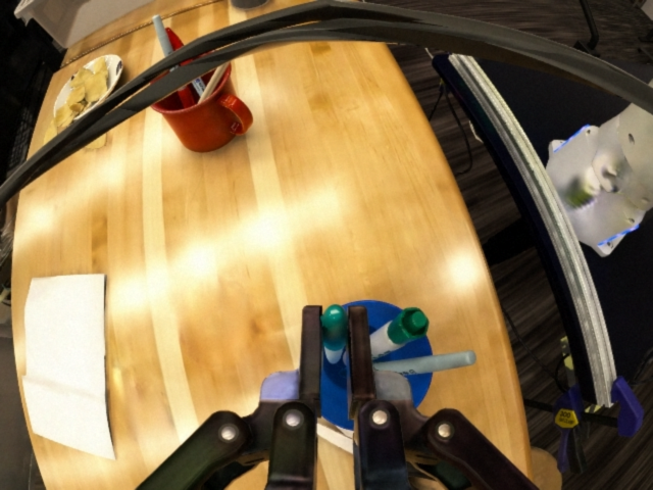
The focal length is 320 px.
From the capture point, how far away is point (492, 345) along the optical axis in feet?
0.883

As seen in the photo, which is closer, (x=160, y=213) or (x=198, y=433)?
(x=198, y=433)

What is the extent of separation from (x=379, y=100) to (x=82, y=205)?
1.277 feet

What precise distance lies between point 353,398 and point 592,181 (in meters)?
0.377

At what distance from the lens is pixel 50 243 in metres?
0.302

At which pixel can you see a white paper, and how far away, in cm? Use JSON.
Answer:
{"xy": [66, 408], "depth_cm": 24.4}

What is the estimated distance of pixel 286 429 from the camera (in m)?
0.076

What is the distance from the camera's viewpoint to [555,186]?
339 mm

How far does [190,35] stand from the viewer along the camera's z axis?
0.395 metres

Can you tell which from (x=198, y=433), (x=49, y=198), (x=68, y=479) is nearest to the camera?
(x=198, y=433)

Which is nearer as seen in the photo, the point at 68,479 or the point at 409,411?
the point at 409,411

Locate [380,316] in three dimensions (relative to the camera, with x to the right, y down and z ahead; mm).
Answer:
(39, 52, 225)

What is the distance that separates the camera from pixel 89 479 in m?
0.223

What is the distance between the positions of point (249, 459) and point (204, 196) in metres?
0.282

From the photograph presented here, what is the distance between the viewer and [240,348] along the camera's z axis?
0.272m

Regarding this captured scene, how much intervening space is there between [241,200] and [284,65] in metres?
0.197

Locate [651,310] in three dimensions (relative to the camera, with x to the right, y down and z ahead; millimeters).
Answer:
(514, 104, 306)

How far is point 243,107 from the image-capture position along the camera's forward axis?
0.270 metres
